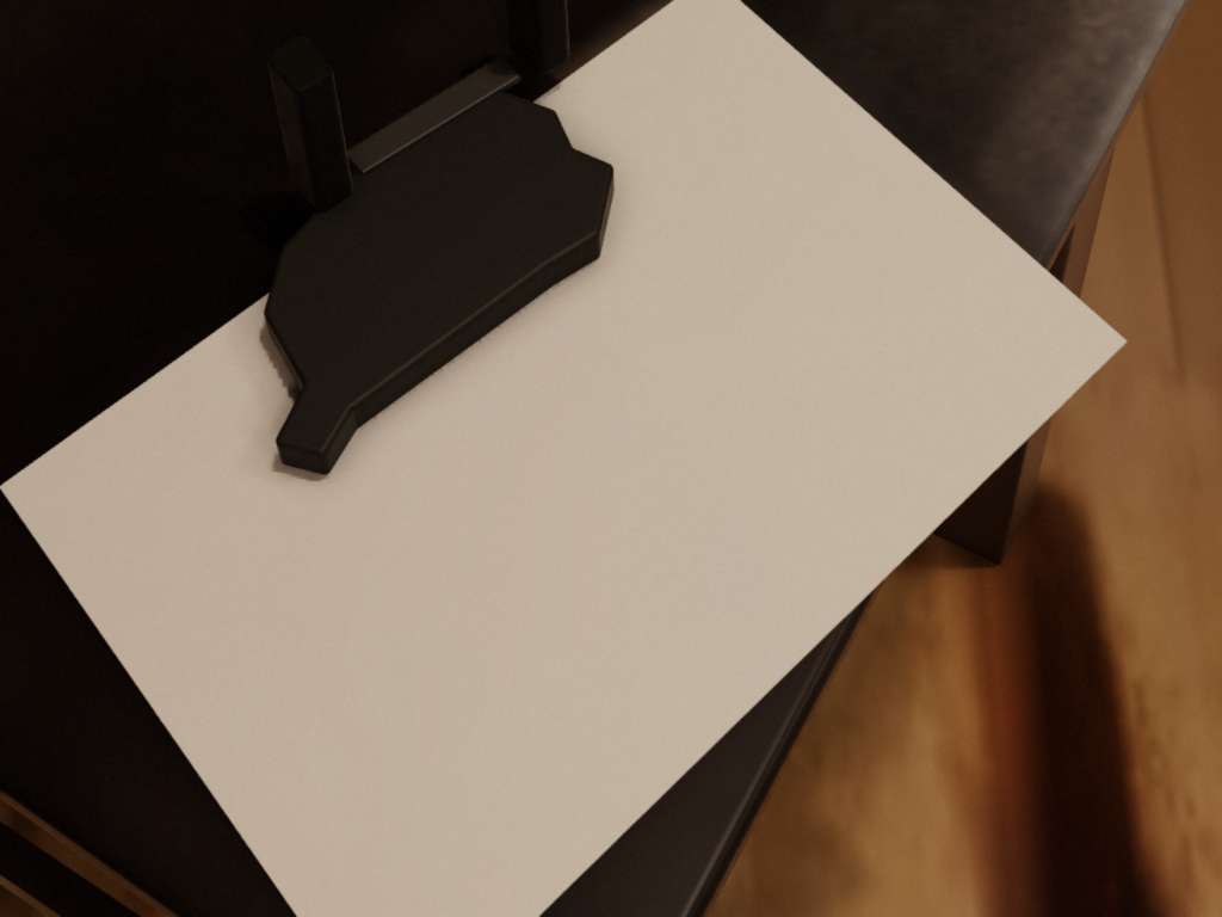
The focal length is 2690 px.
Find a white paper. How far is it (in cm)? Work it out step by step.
Position in the image: (569, 492)
Opposite edges: (188, 759), (965, 199)
Span in the image = √((965 − 188)² + (759 − 199)²) = 958 px
Actual span ≈ 31.2 cm
Distance = focal length × actual span ÷ span in the image = 2690 × 31.2 ÷ 958 = 87.6 cm
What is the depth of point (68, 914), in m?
1.106
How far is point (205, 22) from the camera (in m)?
0.929
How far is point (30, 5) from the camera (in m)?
0.933
